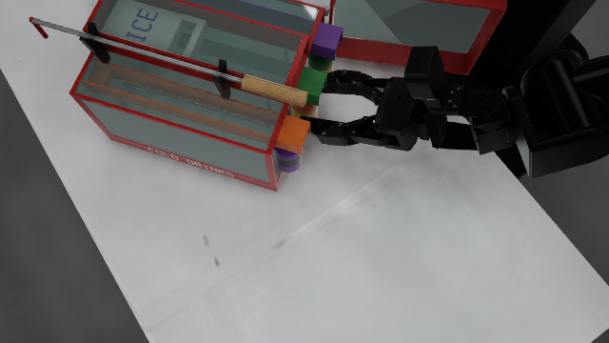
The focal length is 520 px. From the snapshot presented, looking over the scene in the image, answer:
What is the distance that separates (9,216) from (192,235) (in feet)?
3.51

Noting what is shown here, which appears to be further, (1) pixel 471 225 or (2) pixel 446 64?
(2) pixel 446 64

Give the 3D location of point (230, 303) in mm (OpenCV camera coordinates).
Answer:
(-108, 193, 757)

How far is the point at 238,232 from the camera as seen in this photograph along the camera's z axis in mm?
792

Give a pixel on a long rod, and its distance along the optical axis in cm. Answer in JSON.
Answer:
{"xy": [267, 88], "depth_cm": 62.4}

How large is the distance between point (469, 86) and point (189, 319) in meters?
0.99

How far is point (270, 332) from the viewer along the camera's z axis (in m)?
0.74

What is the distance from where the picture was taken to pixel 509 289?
76.5cm

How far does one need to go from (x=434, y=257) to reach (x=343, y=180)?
0.593 feet

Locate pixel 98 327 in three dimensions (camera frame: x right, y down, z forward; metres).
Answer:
(-0.584, 0.441, 1.466)

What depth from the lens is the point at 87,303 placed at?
1.49 m

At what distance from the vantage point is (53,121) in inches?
33.59

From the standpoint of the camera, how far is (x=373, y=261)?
778 mm

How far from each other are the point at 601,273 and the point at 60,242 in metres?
1.60

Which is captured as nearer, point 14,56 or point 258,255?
point 258,255

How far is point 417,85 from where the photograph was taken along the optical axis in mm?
575

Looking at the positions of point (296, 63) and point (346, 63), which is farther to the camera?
point (346, 63)

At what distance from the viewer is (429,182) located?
0.82 m
